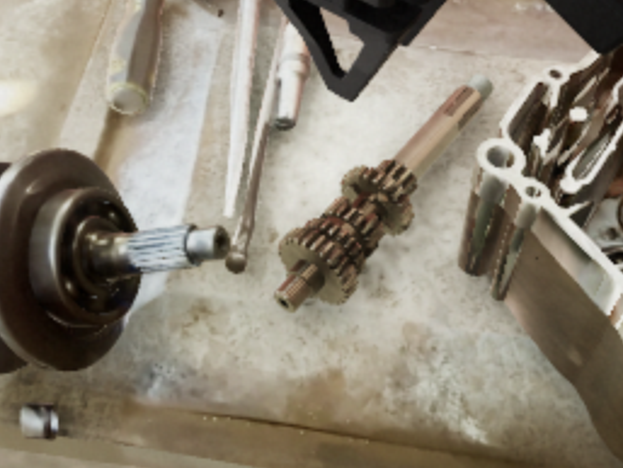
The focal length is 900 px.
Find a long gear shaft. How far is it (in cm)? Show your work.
Position in the image: (347, 229)
Endpoints: (357, 165), (411, 219)
Size in the image = √((411 − 357)² + (219 − 165)²) = 76 px
Real size ≈ 4.4 cm
Distance from the camera = focal length × real size / size in the image = 900 × 4.4 / 76 = 52.1 cm
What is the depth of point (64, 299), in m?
0.441
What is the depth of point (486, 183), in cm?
44.3
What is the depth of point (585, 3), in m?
0.298
